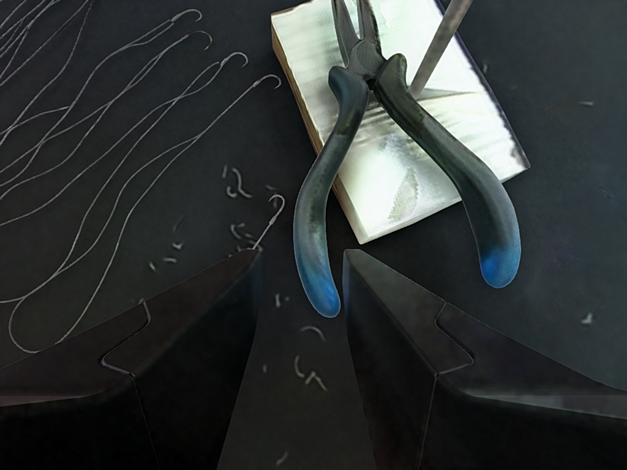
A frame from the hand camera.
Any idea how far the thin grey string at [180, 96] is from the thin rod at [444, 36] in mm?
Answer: 110
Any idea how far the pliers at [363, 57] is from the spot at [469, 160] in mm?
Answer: 53
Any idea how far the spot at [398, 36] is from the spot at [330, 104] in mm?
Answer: 42
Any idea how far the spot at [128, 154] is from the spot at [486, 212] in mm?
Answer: 143
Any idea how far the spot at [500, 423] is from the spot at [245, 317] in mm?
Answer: 52
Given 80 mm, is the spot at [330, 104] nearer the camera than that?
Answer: no
